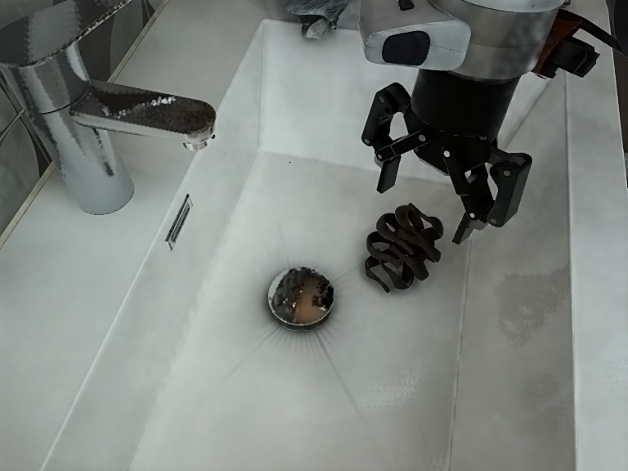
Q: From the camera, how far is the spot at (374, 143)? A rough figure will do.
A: Around 52 cm.
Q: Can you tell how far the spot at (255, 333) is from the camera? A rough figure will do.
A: It's roughly 55 cm from the lens.
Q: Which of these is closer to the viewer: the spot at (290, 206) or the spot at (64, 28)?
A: the spot at (64, 28)
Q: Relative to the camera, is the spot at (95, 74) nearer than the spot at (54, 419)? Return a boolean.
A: False
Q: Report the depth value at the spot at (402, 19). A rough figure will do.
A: Maybe 37 cm.
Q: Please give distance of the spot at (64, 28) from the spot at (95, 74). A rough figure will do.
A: It's about 19 cm.
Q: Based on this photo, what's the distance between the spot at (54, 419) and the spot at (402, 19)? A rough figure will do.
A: Straight line: 35 cm.
